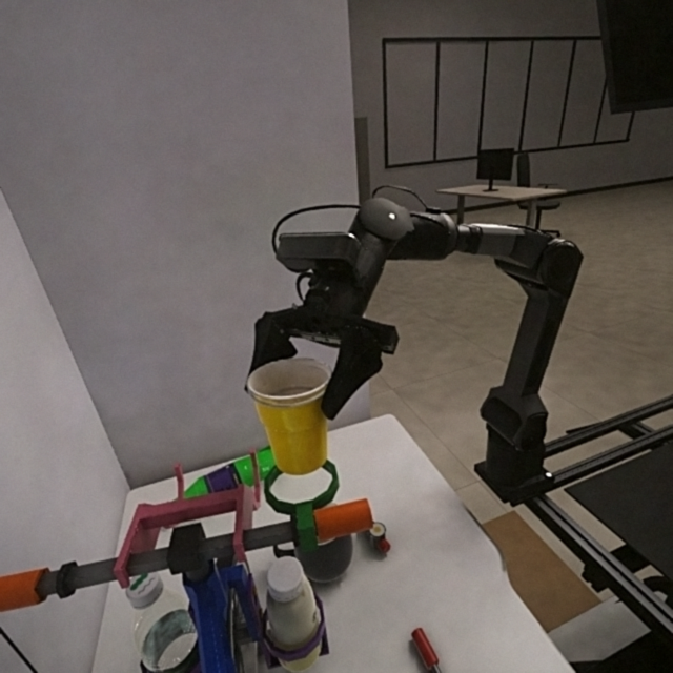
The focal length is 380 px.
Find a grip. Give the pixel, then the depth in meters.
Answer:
(23, 594), 0.290 meters

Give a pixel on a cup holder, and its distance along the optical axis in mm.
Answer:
[310, 545], 319 mm

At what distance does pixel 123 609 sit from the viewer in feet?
1.874

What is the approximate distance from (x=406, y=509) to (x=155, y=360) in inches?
21.43

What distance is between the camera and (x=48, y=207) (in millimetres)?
582

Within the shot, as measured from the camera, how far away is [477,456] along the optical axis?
1.785m

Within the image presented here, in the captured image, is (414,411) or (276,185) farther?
(414,411)

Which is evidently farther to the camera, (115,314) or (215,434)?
(215,434)

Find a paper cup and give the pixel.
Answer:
[262, 384]

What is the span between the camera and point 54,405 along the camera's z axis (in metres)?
0.566

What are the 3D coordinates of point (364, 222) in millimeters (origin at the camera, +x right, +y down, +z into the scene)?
(30, -122, 406)

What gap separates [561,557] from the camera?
1.330m

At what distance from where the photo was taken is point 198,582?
33.2cm

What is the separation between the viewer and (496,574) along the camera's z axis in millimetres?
571

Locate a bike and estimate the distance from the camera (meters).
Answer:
(228,652), 0.344 meters

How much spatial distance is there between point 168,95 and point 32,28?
170 millimetres

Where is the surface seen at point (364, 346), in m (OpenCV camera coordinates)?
(0.023, 0.008, 0.319)

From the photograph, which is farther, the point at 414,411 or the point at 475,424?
the point at 414,411

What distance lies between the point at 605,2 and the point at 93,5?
1585 mm

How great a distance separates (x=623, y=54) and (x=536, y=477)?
5.266ft

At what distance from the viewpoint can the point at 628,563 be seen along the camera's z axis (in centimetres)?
61.0

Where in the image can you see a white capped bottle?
(299, 597)
